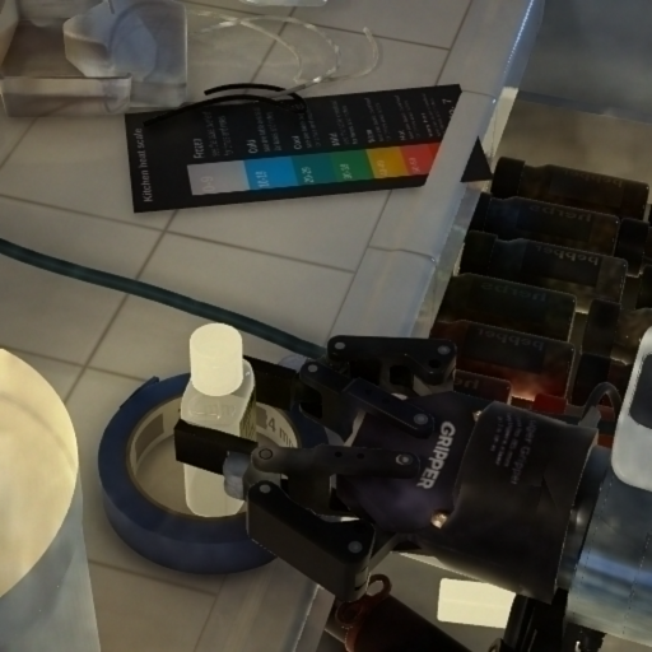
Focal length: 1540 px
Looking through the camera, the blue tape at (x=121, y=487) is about 69.6 cm away.
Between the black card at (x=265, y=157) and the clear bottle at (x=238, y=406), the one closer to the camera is the clear bottle.
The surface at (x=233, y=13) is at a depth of 102.2 cm.
